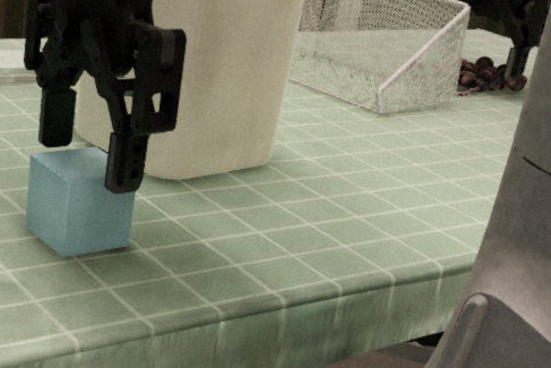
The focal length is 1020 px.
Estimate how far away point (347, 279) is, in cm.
67.5
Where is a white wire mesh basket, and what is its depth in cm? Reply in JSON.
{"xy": [429, 43], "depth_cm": 106.0}
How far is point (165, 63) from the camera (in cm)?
56.9
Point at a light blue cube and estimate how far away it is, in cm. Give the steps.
Location: (69, 207)
Edge pixels: (27, 198), (133, 205)
Apparent size = sqrt((133 - 27)**2 + (205 - 198)**2) = 106 px
Real size ~ 7.1 cm
Distance = focal length * real size / apparent size = 1020 * 7.1 / 106 = 68.3 cm
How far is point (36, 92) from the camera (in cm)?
96.0
